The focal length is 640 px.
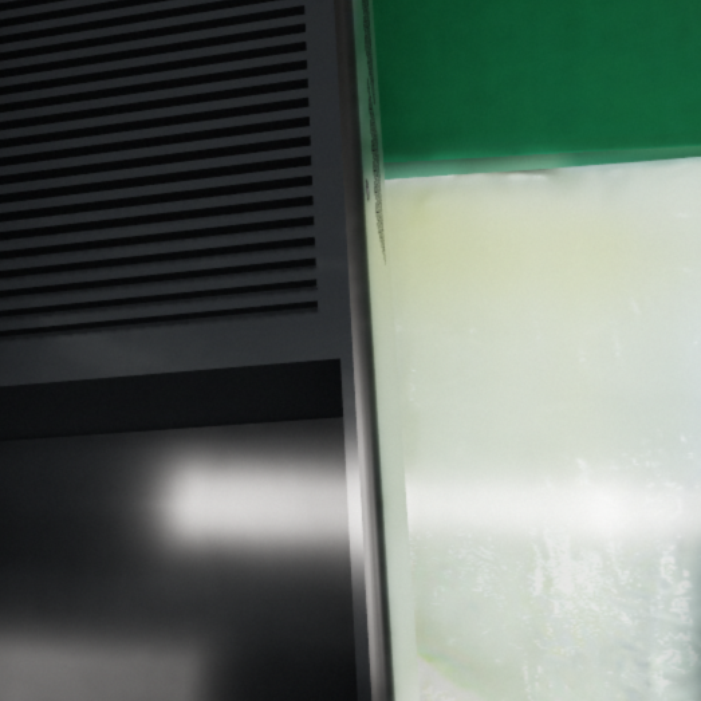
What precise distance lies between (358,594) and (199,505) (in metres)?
0.129

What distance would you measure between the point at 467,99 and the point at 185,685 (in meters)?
0.321

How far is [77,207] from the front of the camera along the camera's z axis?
7.07 inches

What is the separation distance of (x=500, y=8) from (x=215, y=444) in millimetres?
293

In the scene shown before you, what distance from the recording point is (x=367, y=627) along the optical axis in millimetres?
141

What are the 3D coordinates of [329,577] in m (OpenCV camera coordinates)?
(-0.008, 0.088, 0.242)

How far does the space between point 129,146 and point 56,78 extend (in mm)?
31

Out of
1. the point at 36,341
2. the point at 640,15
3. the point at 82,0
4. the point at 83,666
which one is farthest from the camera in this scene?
the point at 640,15

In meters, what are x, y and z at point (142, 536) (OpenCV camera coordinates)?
(-0.085, 0.076, 0.255)

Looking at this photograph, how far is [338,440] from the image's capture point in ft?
0.834

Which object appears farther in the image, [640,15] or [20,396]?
[640,15]

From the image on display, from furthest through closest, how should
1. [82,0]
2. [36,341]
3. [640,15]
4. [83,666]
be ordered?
[640,15] > [83,666] > [82,0] > [36,341]

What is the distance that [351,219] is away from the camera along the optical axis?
16.6 centimetres

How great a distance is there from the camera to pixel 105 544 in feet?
0.842

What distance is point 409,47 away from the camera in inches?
14.70

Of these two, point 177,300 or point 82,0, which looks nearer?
point 177,300

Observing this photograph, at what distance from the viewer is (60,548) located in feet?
0.849

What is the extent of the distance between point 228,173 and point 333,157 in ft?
0.099

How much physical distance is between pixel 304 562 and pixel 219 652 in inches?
1.88

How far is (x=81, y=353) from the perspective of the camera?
6.58 inches

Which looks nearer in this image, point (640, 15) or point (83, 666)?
point (83, 666)

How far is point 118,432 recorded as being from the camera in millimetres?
265

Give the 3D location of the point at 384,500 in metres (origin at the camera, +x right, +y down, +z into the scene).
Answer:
(0.008, 0.037, 0.155)
